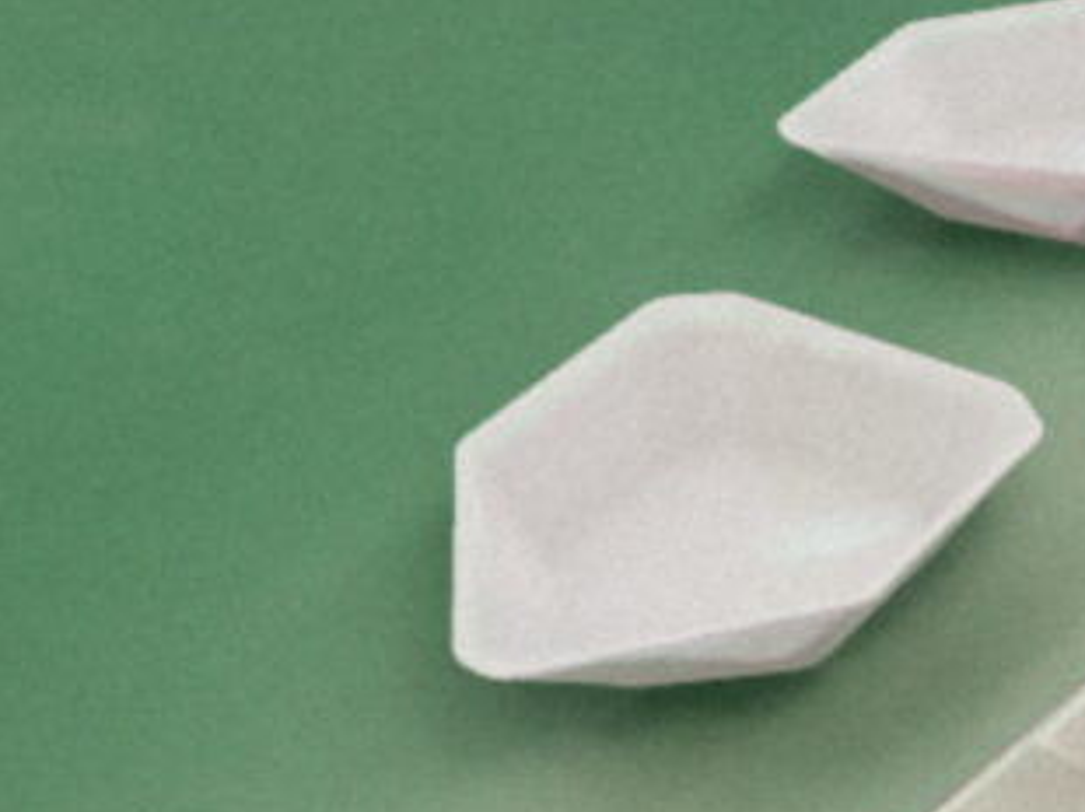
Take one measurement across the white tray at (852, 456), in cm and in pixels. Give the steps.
Physical size ~ 9.3 cm
Edge pixels: (455, 485), (986, 495)
Apparent size = sqrt((986 - 455)**2 + (495 - 485)**2) = 531 px
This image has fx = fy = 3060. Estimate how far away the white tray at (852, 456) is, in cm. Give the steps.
Depth = focal length * physical size / apparent size = 3060 * 9.3 / 531 = 53.6 cm
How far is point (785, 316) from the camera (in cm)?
58.7
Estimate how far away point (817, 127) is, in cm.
66.5
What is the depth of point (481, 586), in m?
0.512
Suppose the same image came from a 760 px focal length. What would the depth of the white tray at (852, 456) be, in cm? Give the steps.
Depth = focal length * physical size / apparent size = 760 * 9.3 / 531 = 13.3 cm
